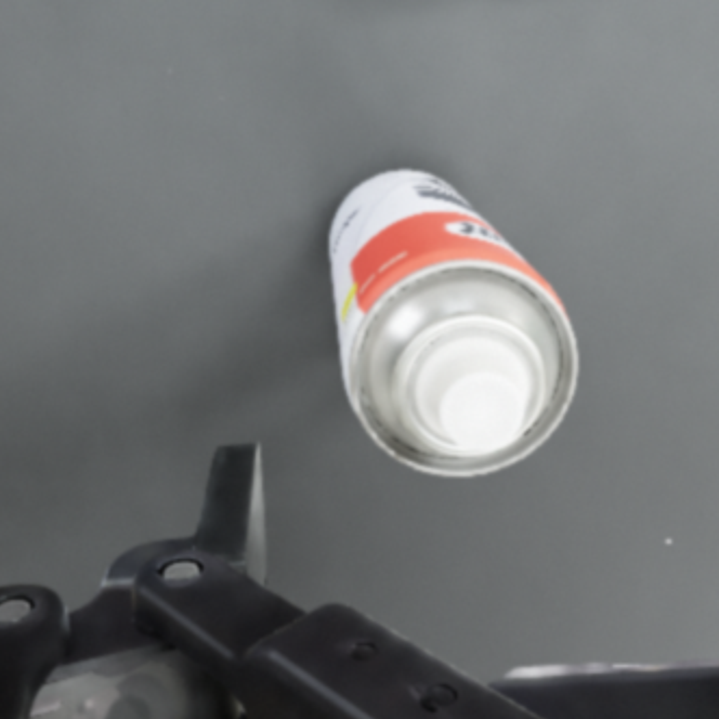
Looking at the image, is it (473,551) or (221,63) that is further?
(473,551)

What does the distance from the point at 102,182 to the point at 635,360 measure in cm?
21.0

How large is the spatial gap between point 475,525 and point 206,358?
0.421ft

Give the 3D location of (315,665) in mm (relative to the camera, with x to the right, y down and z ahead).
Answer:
(-4, 28, 85)

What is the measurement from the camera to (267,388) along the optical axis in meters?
0.35

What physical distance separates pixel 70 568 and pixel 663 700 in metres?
0.33

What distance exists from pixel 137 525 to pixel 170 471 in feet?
0.09

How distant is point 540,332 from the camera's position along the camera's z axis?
200 mm

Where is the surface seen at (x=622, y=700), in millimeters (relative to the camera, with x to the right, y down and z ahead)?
(25, 33, 90)

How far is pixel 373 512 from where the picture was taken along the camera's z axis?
1.227ft

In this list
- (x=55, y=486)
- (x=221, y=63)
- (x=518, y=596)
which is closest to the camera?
(x=221, y=63)

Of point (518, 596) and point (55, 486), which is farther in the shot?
point (518, 596)

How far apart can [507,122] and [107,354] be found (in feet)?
0.56

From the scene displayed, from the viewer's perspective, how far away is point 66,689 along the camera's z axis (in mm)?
101

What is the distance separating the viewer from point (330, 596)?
386 millimetres

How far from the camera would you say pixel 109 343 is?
34.5 centimetres

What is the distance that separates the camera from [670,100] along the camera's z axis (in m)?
0.33

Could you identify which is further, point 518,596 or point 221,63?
point 518,596

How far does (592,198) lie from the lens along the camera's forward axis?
337 mm

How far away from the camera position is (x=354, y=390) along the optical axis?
204 millimetres

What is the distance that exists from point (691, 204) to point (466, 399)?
0.651 ft

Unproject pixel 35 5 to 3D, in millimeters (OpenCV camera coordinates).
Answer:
(-109, -120, 305)

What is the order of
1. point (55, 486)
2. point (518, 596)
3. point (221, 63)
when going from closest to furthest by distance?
point (221, 63) < point (55, 486) < point (518, 596)
